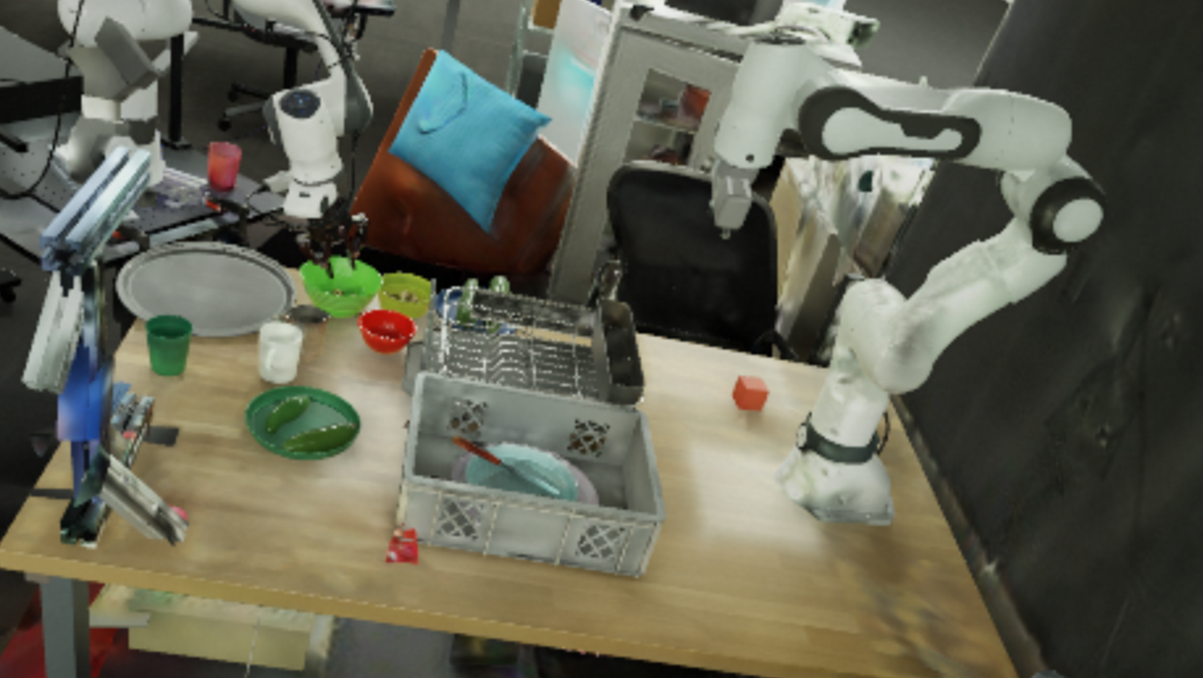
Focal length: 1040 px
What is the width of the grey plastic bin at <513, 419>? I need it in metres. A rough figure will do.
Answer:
0.4m
